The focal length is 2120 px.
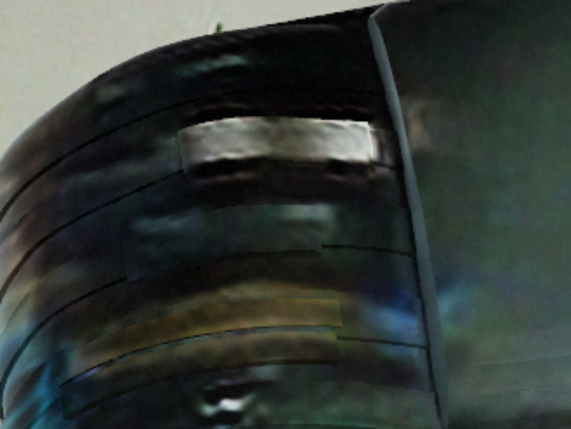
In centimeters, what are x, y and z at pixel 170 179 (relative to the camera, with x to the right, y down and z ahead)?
(-2.0, -0.6, 36.3)

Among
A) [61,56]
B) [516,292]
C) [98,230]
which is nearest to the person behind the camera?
[516,292]

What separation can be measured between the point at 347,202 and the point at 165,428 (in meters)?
0.050

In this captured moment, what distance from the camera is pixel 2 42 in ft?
3.344

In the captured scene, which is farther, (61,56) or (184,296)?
(61,56)

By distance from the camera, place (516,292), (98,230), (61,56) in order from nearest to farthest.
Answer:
(516,292) < (98,230) < (61,56)

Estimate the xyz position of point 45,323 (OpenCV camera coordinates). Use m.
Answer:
(-0.041, 0.019, 0.367)

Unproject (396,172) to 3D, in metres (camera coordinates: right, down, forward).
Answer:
(0.019, -0.007, 0.370)

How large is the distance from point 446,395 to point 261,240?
0.041 metres

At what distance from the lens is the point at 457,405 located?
0.340 m

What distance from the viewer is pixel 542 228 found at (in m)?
0.347

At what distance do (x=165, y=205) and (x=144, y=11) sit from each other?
0.675 meters

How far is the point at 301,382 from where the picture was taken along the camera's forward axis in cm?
34.4

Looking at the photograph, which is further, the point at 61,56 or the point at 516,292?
the point at 61,56

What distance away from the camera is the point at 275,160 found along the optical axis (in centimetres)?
36.2

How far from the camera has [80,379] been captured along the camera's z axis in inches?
13.97

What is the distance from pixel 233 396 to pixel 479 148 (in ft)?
0.192

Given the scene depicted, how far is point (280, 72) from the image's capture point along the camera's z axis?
0.371m

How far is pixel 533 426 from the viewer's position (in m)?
0.343

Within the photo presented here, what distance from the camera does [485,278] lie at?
0.343m

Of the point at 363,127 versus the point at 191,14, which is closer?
the point at 363,127

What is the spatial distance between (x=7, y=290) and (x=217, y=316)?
0.054m

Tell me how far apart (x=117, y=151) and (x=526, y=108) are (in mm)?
72
